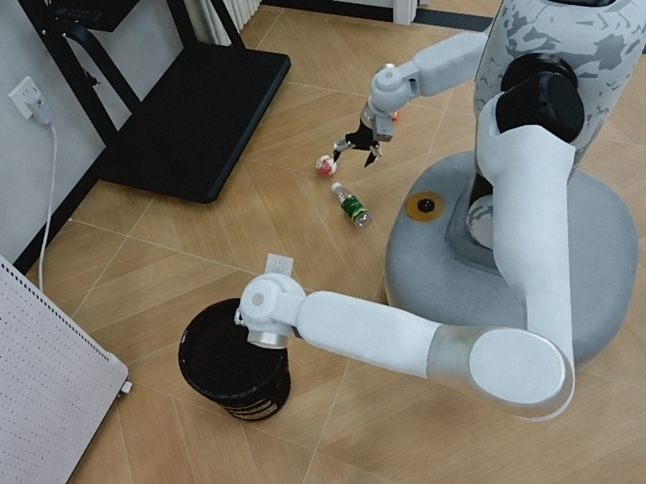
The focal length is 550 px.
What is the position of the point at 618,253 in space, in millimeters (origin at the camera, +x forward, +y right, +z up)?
(1222, 657, -25)

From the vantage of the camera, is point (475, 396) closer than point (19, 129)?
Yes

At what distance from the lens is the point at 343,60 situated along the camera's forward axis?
210.1 centimetres

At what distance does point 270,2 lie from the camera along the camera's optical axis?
2.35 metres

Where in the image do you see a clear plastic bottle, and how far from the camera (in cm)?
[352,202], 164.2 cm

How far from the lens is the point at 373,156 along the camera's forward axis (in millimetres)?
1506

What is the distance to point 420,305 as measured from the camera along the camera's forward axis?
1228 mm

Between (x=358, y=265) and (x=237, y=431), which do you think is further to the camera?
(x=358, y=265)

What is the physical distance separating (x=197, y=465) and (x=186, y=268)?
22.45 inches

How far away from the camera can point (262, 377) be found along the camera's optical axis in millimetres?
1408

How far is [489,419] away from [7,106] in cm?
149.4

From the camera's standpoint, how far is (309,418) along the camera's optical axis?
1.35 metres

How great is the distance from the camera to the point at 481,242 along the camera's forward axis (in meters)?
1.14

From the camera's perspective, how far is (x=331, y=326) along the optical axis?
2.303 feet

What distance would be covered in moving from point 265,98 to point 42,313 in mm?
1098

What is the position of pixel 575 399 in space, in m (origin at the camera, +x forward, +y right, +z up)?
(1.307, 0.601, -0.375)

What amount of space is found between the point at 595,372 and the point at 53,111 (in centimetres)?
166.0

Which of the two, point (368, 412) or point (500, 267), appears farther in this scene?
point (368, 412)
